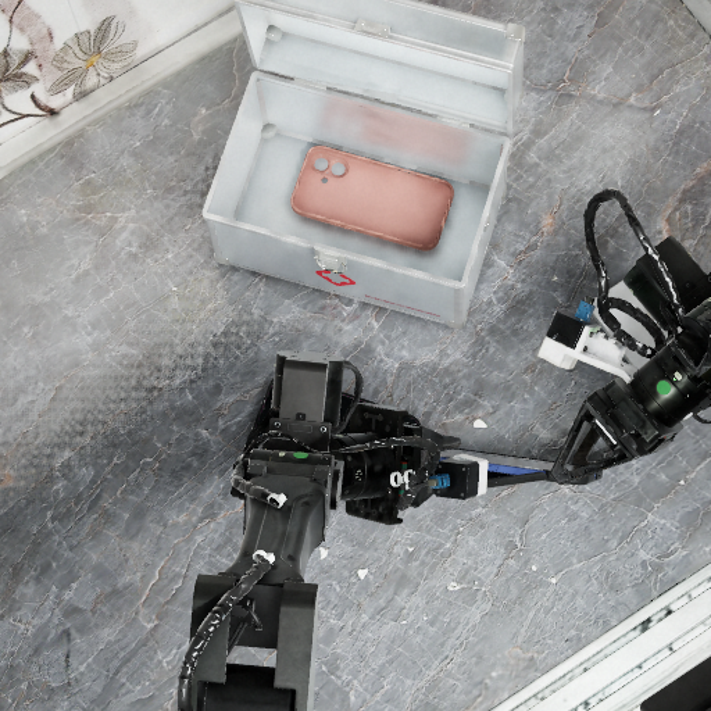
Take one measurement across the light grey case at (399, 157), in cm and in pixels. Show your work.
True span ~ 26.3 cm
Opposite edges: (231, 127), (506, 177)
Span in the image = sqrt((506 - 231)**2 + (177 - 127)**2) = 280 px
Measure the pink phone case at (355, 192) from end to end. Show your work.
True span ~ 15.2 cm
Opposite edges: (298, 176), (446, 219)
Span in the image = sqrt((446 - 298)**2 + (219 - 176)**2) = 154 px
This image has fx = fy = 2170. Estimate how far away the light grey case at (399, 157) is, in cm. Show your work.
Distance = focal length * true span / span in the image = 2170 * 26.3 / 280 = 203.8 cm
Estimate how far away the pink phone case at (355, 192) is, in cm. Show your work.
Distance = focal length * true span / span in the image = 2170 * 15.2 / 154 = 214.2 cm
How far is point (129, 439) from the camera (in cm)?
205.7
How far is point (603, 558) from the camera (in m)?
2.001
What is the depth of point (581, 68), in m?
2.168
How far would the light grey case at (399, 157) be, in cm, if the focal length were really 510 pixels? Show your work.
Distance = focal length * true span / span in the image = 510 * 26.3 / 280 = 47.9 cm
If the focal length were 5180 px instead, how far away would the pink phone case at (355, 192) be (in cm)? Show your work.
Distance = focal length * true span / span in the image = 5180 * 15.2 / 154 = 511.3 cm
